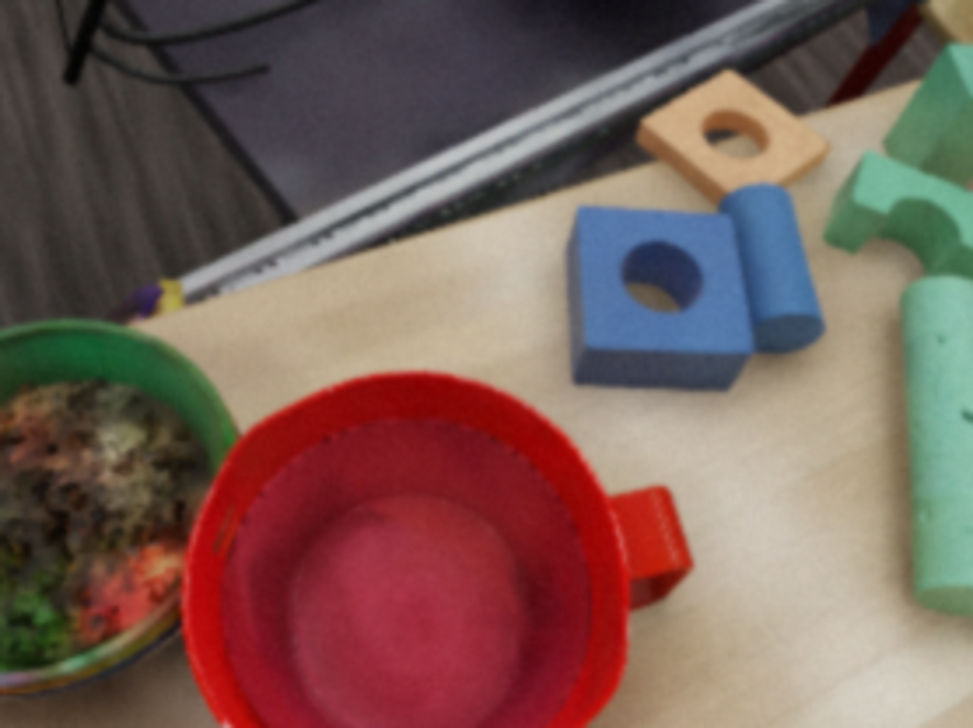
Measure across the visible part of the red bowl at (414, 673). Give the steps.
Physical size ≈ 14.2 cm
Opposite edges: (217, 478), (597, 710)
Size in the image = sqrt((597 - 217)^2 + (710 - 478)^2) = 445 px
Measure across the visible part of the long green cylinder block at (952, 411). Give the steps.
Physical size ≈ 15.3 cm
Opposite edges: (943, 277), (967, 615)
Size in the image = sqrt((967 - 943)^2 + (615 - 277)^2) = 339 px
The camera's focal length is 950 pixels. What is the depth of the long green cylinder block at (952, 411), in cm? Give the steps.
Depth = focal length * physical size / size in the image = 950 * 15.3 / 339 = 42.9 cm
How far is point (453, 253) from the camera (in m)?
0.46
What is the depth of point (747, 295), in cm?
43.9
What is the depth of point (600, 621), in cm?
31.8
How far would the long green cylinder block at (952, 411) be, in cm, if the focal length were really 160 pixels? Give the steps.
Depth = focal length * physical size / size in the image = 160 * 15.3 / 339 = 7.2 cm
